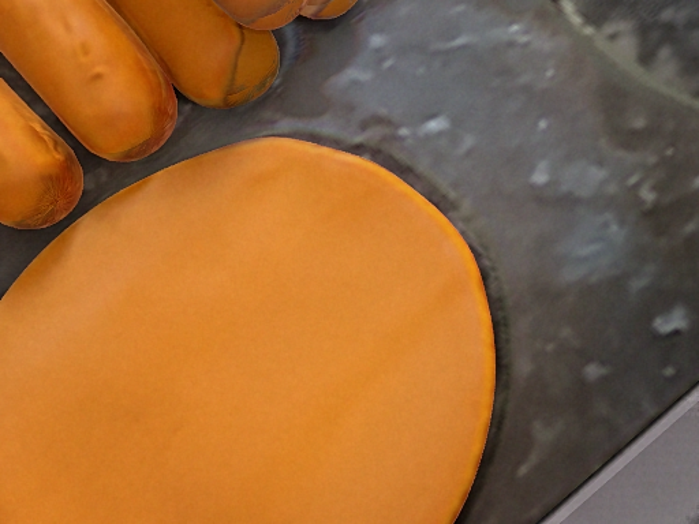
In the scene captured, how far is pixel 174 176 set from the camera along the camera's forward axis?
0.280m

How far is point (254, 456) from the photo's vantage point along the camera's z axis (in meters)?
0.242

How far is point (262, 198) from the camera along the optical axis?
271mm

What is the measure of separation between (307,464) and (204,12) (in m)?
0.128

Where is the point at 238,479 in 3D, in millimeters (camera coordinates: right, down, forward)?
(-27, 52, 240)

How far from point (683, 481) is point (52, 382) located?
367mm

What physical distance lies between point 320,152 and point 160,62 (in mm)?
55

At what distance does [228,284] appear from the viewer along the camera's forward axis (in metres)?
0.262

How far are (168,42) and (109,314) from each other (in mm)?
78

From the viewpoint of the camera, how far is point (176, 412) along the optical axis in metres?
0.250

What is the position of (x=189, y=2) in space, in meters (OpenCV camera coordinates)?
(-0.045, -0.073, 0.280)

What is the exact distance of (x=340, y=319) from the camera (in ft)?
0.830

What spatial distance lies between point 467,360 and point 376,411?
2.5 cm

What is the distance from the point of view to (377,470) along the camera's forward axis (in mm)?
235

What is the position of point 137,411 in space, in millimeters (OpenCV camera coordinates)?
(-53, 38, 252)

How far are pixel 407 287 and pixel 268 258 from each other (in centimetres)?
3.8

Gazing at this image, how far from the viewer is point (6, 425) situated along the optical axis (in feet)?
0.838

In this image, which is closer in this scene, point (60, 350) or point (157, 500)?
point (157, 500)

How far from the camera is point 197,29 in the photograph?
0.277 meters

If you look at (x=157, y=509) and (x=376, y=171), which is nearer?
(x=157, y=509)

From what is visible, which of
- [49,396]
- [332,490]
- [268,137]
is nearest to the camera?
[332,490]

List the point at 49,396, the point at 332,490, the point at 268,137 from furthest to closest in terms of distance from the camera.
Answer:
the point at 268,137
the point at 49,396
the point at 332,490

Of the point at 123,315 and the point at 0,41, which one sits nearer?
the point at 123,315
